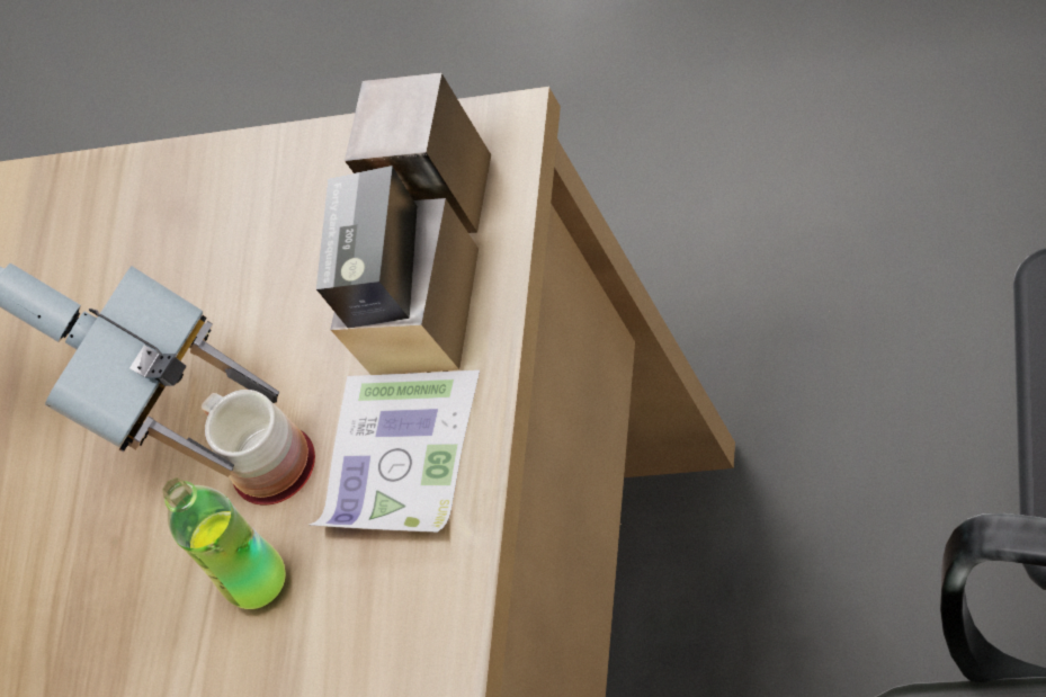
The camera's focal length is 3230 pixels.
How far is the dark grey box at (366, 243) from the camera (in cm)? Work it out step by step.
Physical size ≈ 15.1 cm
Endpoints: (361, 326), (372, 170)
Size in pixels = √((372 - 361)² + (326 - 170)²) = 156 px
Distance from the camera = focal length · physical size / size in pixels = 3230 · 15.1 / 156 = 312.6 cm
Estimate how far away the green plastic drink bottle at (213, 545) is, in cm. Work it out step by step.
Physical size ≈ 6.1 cm
Endpoints: (196, 562), (244, 518)
Size in pixels = √((244 - 196)² + (562 - 518)²) = 65 px
Distance from the camera = focal length · physical size / size in pixels = 3230 · 6.1 / 65 = 303.1 cm
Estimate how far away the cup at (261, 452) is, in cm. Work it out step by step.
Physical size ≈ 11.8 cm
Endpoints: (207, 397), (292, 483)
Size in pixels = √((292 - 207)² + (483 - 397)²) = 121 px
Distance from the camera = focal length · physical size / size in pixels = 3230 · 11.8 / 121 = 315.0 cm
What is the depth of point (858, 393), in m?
3.862
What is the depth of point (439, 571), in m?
3.046
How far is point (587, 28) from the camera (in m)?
4.296
